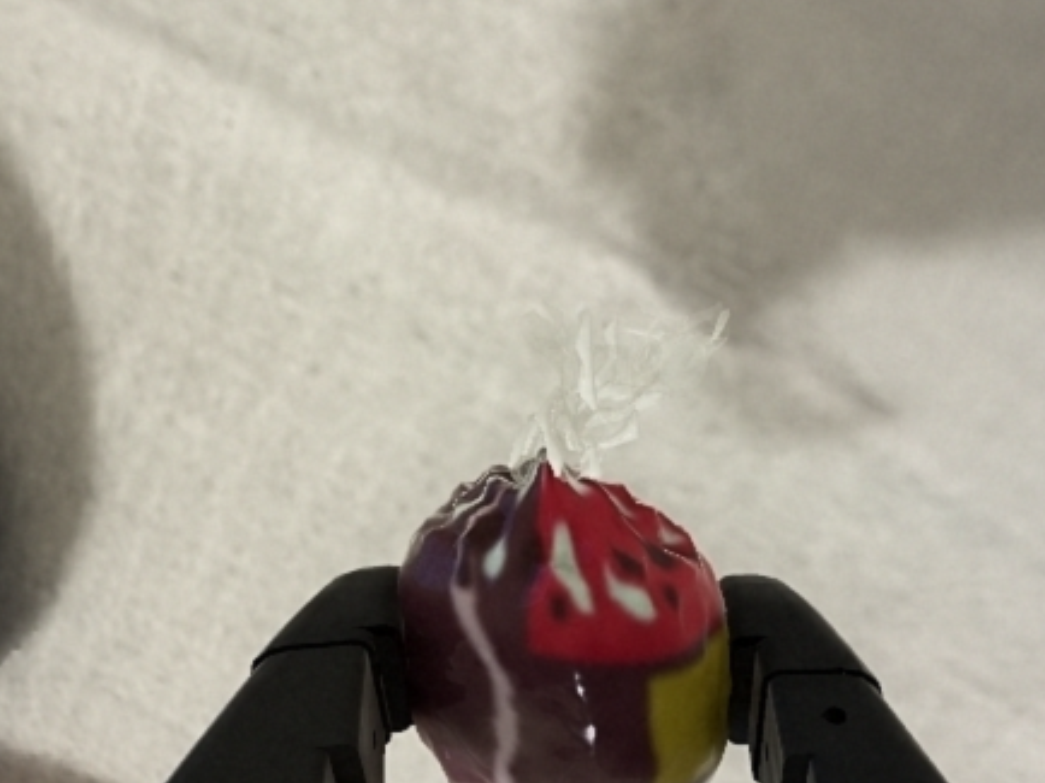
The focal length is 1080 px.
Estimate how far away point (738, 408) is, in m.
0.129
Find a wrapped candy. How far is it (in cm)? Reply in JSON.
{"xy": [624, 649], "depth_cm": 7.3}
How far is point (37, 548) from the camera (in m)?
0.168
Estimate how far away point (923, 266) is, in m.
0.118
